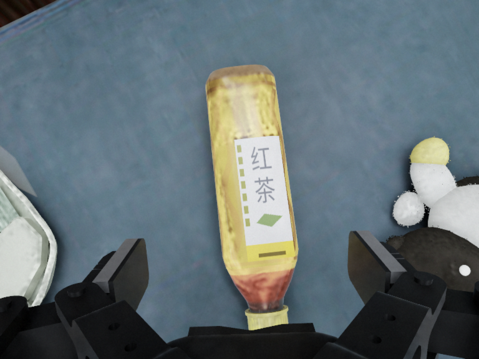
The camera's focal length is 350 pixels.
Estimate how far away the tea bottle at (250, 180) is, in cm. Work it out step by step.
Actual size ~ 18.7 cm
Endpoints: (235, 66), (268, 312)
Size in the image = sqrt((268 - 235)**2 + (312 - 66)**2) = 248 px
Depth = focal length * actual size / size in the image = 350 * 18.7 / 248 = 26.4 cm
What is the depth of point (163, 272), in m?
0.299
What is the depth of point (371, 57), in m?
0.332
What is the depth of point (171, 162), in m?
0.316
